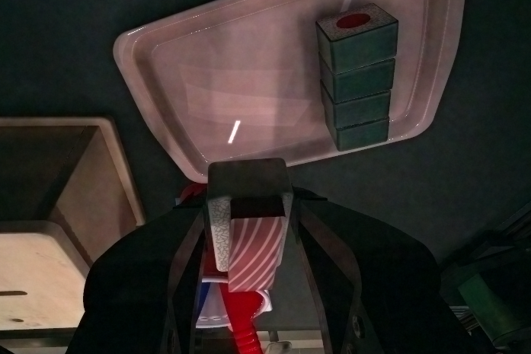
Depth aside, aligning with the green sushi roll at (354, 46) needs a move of 6.3 cm to the right and 6.5 cm up.
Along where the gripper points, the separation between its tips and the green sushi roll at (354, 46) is 4.6 cm.
